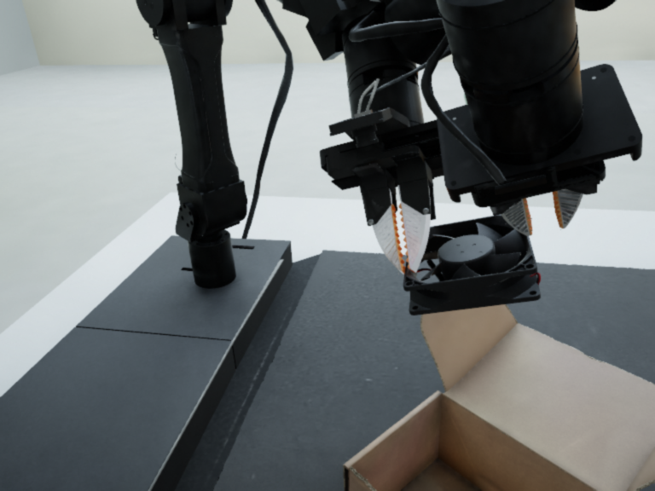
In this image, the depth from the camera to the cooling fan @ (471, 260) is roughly 0.39 meters.
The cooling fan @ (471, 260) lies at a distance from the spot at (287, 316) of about 0.44 meters.
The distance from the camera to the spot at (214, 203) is 0.69 meters.
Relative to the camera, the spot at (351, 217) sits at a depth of 1.10 meters.
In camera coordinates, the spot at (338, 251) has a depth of 0.95 meters.
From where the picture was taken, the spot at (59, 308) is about 0.85 meters away.
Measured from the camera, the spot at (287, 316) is 0.78 meters away.
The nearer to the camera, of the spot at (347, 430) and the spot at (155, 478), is the spot at (155, 478).
